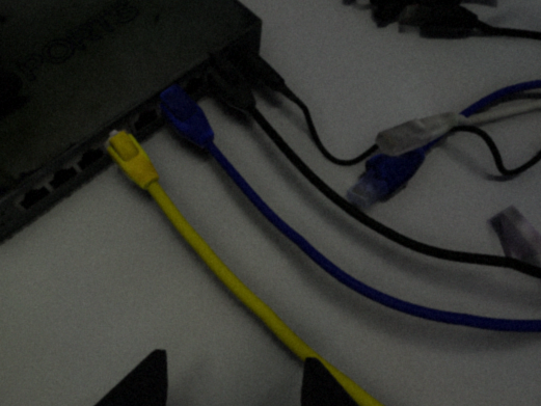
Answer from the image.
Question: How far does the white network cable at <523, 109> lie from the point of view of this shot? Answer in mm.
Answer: Maybe 215 millimeters.

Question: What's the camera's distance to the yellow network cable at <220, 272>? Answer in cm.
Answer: It's roughly 15.8 centimeters from the lens.

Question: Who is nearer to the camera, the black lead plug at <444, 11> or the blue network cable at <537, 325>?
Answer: Should be the blue network cable.

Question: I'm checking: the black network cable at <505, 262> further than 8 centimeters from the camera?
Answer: Yes.

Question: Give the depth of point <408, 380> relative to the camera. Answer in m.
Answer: Estimated at 0.162 meters.

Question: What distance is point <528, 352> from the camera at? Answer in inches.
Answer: It's 6.8 inches away.

